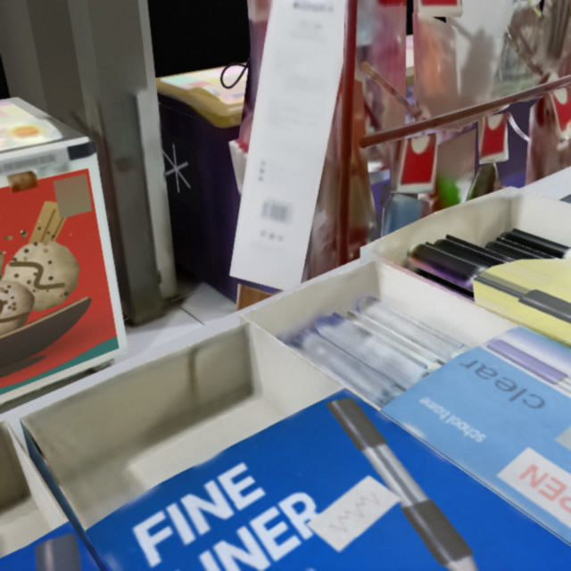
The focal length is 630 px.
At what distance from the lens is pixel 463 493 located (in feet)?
0.47

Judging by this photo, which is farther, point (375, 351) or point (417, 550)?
point (375, 351)

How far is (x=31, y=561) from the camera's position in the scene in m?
0.13

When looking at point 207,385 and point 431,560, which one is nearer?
point 431,560

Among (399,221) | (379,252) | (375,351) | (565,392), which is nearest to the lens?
(565,392)

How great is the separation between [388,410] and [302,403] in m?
0.04

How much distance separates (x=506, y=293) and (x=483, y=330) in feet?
0.05

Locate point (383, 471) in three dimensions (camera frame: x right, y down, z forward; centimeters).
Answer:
(2.3, 4.4, 15.0)

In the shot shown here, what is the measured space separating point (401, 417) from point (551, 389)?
0.145 feet

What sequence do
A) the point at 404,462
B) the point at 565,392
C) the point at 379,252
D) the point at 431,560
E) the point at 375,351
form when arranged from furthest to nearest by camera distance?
the point at 379,252, the point at 375,351, the point at 565,392, the point at 404,462, the point at 431,560

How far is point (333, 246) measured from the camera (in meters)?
0.56

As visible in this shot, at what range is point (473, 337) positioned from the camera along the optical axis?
0.740ft

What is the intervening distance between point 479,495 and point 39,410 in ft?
0.38

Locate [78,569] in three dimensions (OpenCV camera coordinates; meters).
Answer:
(-0.042, 0.057, 0.127)

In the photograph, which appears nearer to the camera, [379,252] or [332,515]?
[332,515]

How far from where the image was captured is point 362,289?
255mm

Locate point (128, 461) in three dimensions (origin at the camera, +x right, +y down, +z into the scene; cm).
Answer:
(-4.7, 5.3, 19.1)

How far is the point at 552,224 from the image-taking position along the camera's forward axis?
295 mm

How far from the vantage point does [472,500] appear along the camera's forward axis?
0.469 ft

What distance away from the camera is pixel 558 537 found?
0.444 ft

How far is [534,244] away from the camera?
0.946 feet

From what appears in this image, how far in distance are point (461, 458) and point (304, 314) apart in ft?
0.32

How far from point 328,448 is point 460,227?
0.556 ft
